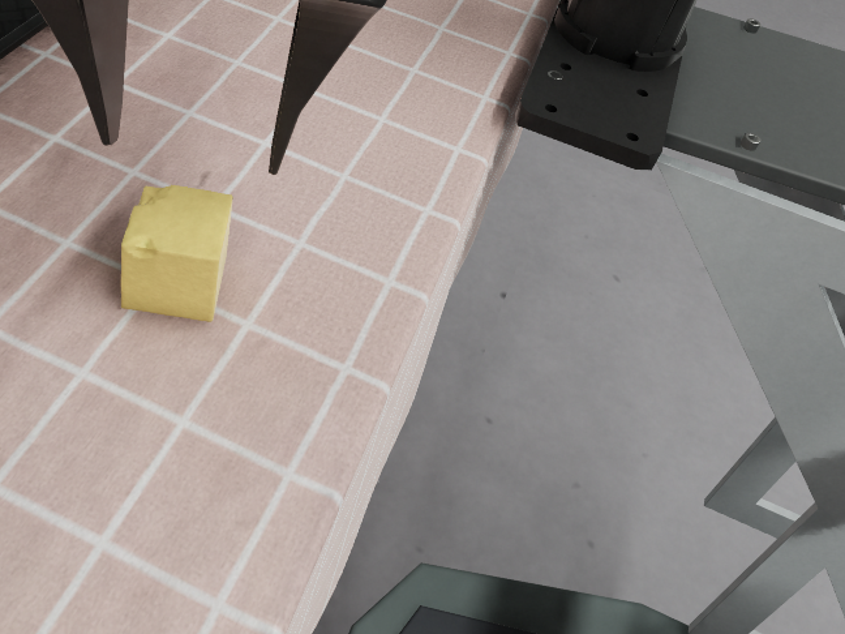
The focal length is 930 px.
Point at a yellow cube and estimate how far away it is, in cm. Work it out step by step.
Location: (158, 262)
Opposite edges: (164, 314), (183, 186)
Span in pixels = sqrt((183 - 164)**2 + (314 - 186)**2) = 129 px
Actual span ~ 4.7 cm
Distance = focal length * actual span / span in pixels = 930 * 4.7 / 129 = 33.9 cm
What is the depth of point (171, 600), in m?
0.267
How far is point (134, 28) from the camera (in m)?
0.467
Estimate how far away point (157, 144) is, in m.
0.407
